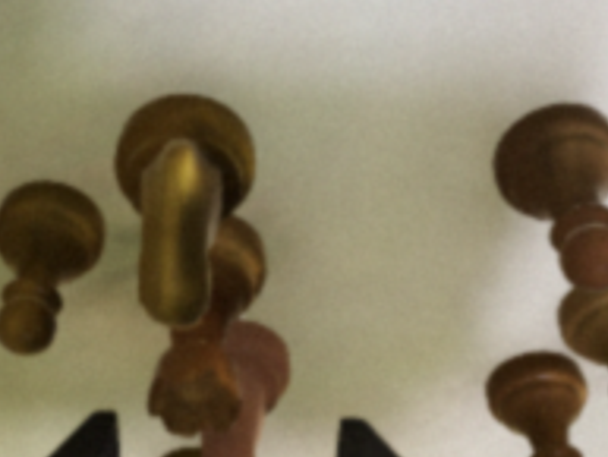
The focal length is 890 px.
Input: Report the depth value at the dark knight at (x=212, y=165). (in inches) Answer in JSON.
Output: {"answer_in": 3.6}
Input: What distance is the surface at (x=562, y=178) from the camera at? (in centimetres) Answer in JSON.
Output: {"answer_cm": 9.5}
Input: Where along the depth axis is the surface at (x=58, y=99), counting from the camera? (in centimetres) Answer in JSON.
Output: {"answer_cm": 9.5}
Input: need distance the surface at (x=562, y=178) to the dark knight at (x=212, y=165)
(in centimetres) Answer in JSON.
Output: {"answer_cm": 3.5}
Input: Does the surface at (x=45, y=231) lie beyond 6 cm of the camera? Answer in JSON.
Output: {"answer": true}
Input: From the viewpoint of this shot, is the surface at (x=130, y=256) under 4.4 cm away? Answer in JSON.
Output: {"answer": false}
